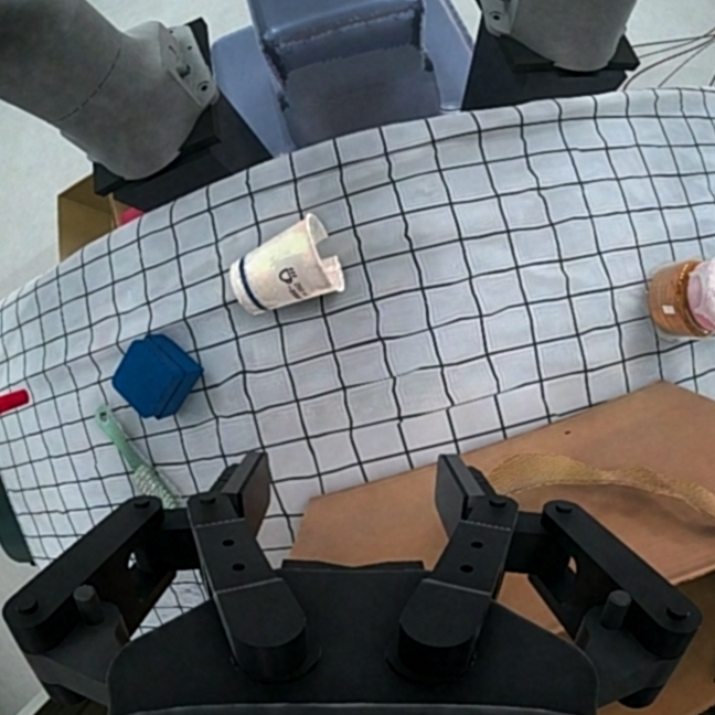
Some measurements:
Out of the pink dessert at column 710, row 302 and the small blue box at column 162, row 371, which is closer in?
pink dessert
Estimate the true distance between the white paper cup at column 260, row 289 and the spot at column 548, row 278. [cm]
27.1
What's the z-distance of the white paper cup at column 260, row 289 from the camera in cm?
34.9
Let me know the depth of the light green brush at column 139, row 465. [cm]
43.1
